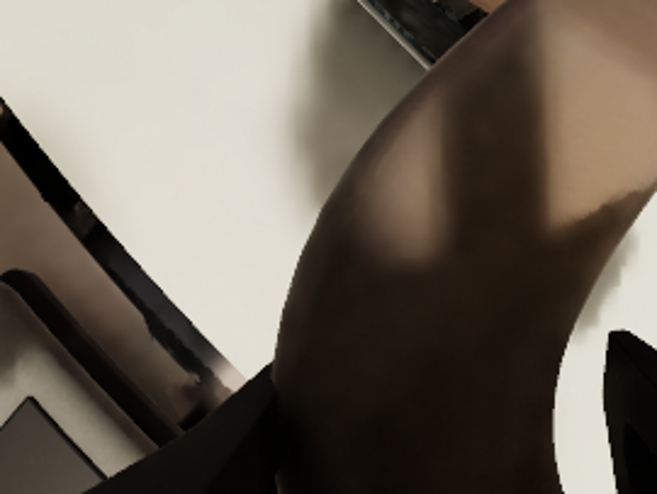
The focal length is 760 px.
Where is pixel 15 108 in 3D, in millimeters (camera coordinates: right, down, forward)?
(-117, -47, 263)

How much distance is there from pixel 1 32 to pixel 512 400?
252 mm

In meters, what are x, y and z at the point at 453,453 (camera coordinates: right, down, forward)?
(0.014, 0.024, 0.085)

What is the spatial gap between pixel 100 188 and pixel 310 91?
80 mm

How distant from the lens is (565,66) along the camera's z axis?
91 mm

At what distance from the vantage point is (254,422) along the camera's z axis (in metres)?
0.09

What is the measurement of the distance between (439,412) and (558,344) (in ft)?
0.07

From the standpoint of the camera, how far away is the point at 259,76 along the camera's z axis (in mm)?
257

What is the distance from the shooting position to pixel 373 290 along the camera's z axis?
3.43 inches

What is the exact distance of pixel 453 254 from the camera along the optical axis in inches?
3.39

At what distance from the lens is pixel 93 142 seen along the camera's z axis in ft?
0.85

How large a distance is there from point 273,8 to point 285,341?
19.1cm

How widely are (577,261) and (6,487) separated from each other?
0.70m

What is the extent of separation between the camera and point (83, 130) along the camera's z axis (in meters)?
0.26

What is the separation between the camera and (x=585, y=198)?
0.293 ft

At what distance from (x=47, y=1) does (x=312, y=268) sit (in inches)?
8.79

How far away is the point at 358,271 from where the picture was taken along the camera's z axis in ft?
0.29

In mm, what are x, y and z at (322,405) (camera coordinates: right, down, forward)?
(-1, 19, 88)
